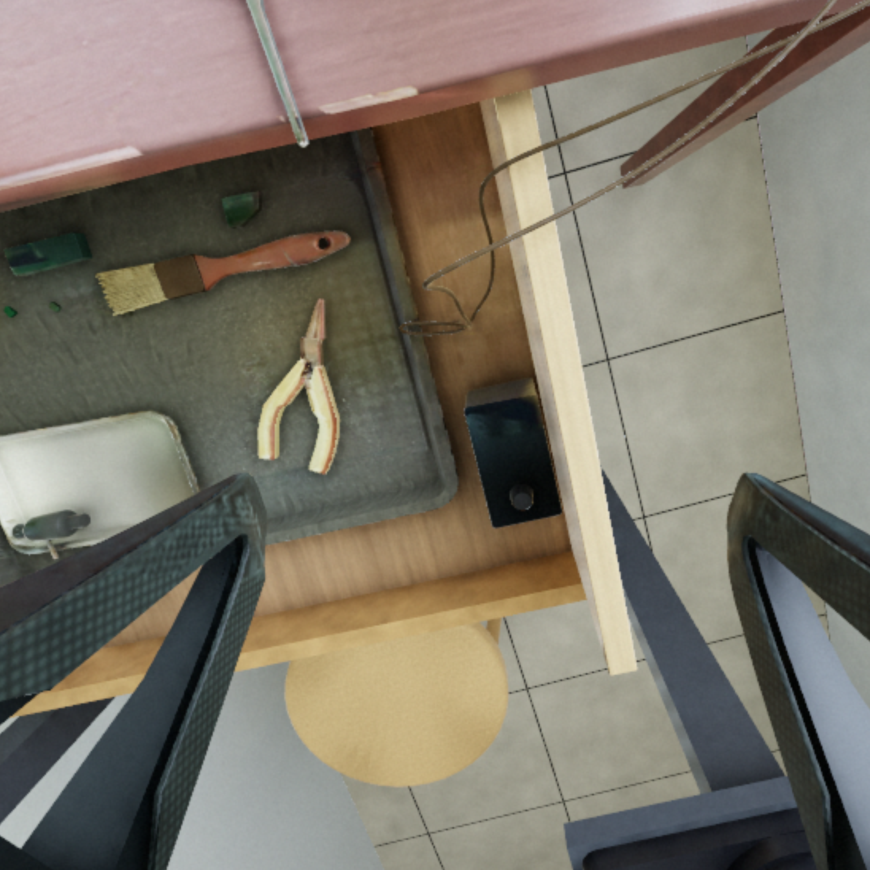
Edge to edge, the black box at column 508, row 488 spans 0.048 metres.
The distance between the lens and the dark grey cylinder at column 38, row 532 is 0.368 metres.
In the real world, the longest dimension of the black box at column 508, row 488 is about 0.099 metres.
